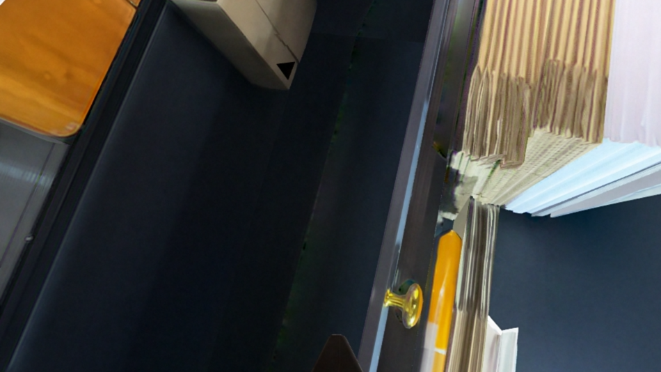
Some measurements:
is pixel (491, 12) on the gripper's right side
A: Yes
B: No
A
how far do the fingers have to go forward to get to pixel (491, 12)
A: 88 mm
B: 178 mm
B
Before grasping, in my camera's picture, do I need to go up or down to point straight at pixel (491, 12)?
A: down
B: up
B
